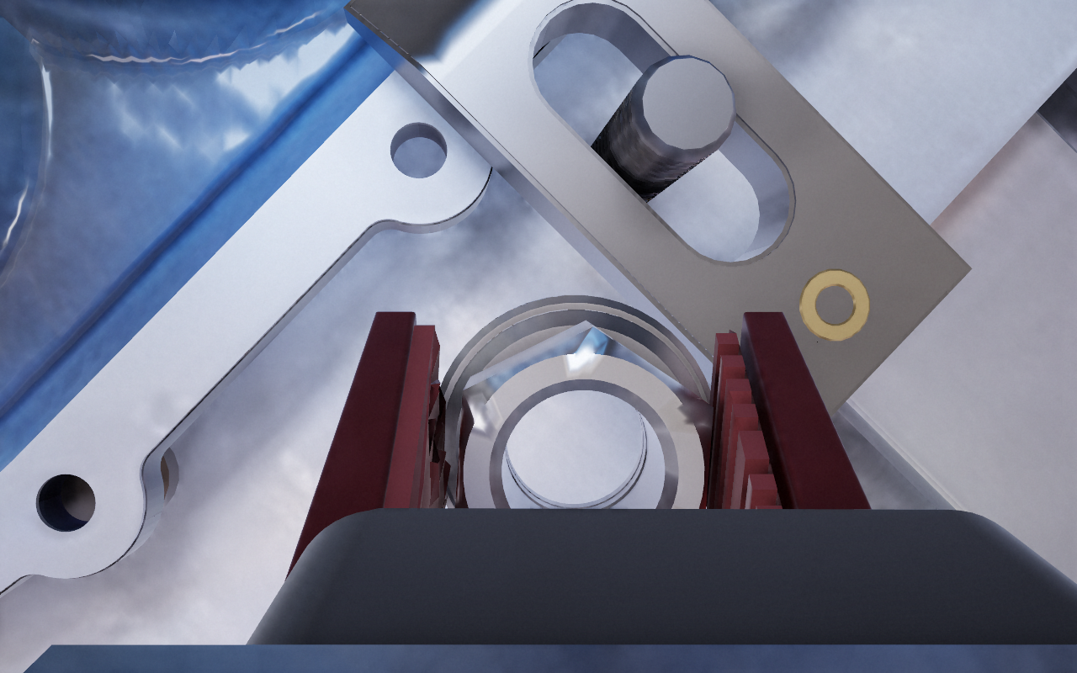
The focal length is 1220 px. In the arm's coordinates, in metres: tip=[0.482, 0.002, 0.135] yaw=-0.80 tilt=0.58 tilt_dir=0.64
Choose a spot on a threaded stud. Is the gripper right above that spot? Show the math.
Threaded stud: pixel (670, 121)
Spot straight below the gripper: (508, 383)
Error right in the image ~ 0.017 m
Error up in the image ~ 0.036 m
Image right, in the arm's axes = (cos(yaw), sin(yaw)) = (cos(-0.80), sin(-0.80)) = (0.697, -0.717)
Image up, in the arm's axes = (-sin(yaw), cos(yaw)) = (0.717, 0.697)
Move = error right * image right + error up * image up = 0.017 * (0.697, -0.717) + 0.036 * (0.717, 0.697) = (0.038, 0.013) m
New position = tip + move = (0.482, 0.002) + (0.038, 0.013) = (0.520, 0.015) m
Distance to move = sqrt(0.038**2 + 0.013**2) = 0.040 m
Lined up (within 0.02 m)? 0.040 >= 0.02, so no
